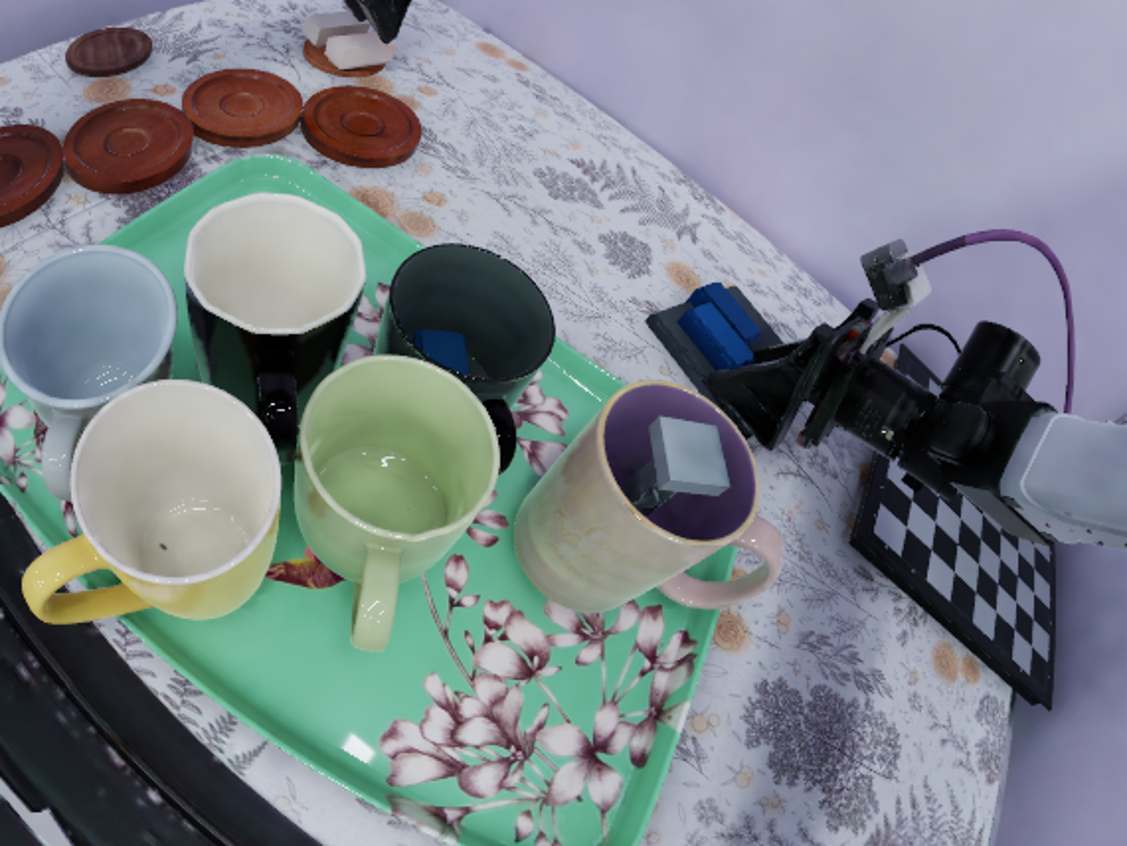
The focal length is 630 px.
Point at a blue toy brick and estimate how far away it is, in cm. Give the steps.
Location: (716, 291)
Endpoints: (698, 288), (760, 334)
Apparent size = sqrt((760 - 698)^2 + (334 - 288)^2) = 77 px
Real size ≈ 6.7 cm
Distance = focal length * real size / apparent size = 630 * 6.7 / 77 = 54.8 cm
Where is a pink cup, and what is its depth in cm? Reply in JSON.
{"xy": [621, 550], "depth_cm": 26.5}
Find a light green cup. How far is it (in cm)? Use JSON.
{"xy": [382, 465], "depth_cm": 32.8}
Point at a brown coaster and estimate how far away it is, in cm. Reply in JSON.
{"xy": [121, 161], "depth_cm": 35.6}
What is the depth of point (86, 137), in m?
0.35
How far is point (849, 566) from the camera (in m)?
0.45
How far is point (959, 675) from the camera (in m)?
0.43
